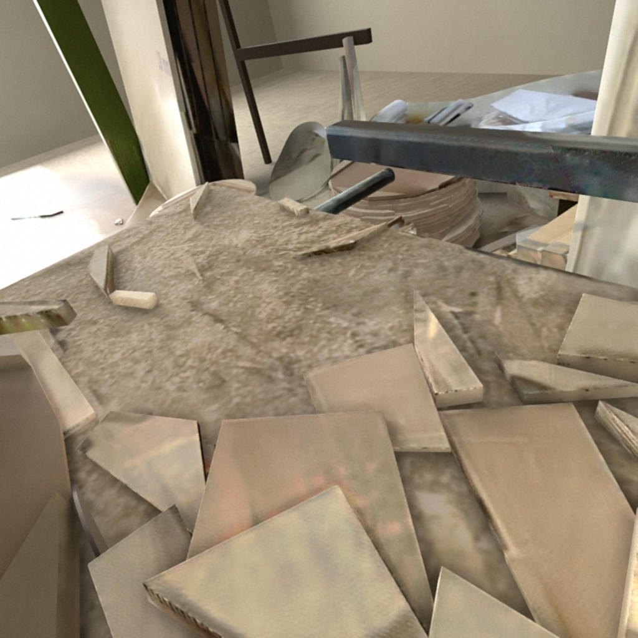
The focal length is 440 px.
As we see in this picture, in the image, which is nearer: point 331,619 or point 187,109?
point 331,619

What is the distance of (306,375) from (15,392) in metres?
0.207

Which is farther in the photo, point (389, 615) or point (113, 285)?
point (113, 285)

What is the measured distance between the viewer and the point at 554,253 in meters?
0.798

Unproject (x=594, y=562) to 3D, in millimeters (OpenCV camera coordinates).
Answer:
(100, 89, 161)

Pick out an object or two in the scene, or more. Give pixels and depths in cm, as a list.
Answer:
- wooden offcut (24, 319): 27.4 cm

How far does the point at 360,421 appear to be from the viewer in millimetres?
221

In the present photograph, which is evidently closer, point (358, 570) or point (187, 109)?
point (358, 570)

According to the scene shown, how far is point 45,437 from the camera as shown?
0.873 feet

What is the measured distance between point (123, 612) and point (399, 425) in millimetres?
138

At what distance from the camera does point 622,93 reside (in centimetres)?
56.4

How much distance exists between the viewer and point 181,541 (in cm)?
18.1

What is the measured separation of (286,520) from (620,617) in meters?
0.117

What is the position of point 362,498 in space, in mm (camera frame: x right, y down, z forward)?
(19, 77, 191)

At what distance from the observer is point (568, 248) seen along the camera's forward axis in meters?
0.795

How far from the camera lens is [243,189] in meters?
1.943

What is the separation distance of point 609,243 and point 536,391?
1.834 ft

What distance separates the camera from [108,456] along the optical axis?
9.75 inches
